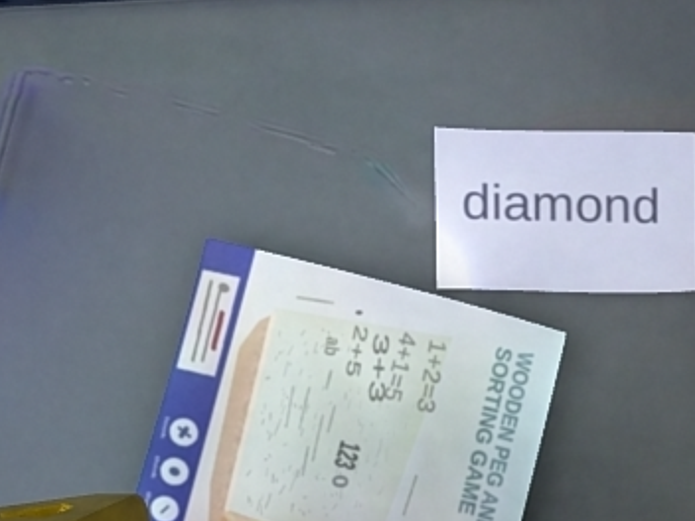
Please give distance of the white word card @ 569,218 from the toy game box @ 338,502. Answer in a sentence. distance from the white word card @ 569,218 to the toy game box @ 338,502 is roughly 17.1 centimeters
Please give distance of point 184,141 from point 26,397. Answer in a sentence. distance from point 184,141 to point 26,397 is roughly 14.4 centimeters
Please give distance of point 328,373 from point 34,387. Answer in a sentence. distance from point 328,373 to point 34,387 is roughly 14.7 centimeters
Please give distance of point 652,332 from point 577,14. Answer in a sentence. distance from point 652,332 to point 577,14 is roughly 15.6 centimeters
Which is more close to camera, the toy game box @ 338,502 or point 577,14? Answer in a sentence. Between the toy game box @ 338,502 and point 577,14, the lens is nearest to the toy game box @ 338,502.
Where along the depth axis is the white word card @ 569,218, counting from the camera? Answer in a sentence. From where the picture was taken, the white word card @ 569,218 is about 35.4 centimeters away.
